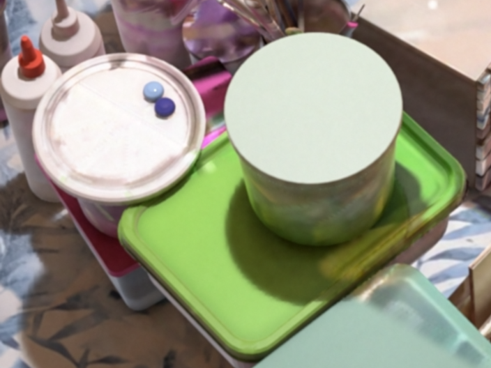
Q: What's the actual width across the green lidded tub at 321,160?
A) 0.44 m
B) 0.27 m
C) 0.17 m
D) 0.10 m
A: D
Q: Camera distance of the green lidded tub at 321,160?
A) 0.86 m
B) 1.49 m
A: B
